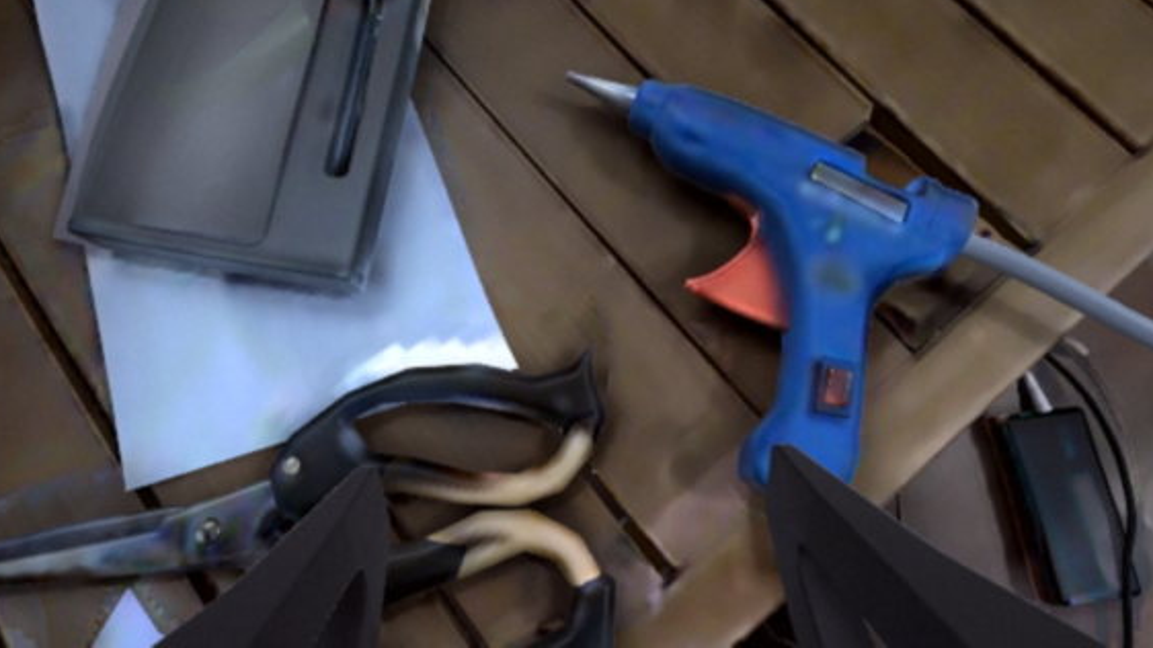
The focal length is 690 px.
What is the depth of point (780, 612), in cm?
51.4
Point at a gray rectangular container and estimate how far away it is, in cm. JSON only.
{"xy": [193, 91], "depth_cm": 20.6}
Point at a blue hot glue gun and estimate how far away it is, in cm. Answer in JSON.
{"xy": [749, 160], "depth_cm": 19.8}
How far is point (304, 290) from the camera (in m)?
0.216
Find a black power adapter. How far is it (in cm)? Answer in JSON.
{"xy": [1069, 540], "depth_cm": 50.2}
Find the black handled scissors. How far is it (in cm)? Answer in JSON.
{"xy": [220, 519], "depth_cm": 19.2}
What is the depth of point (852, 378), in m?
0.184
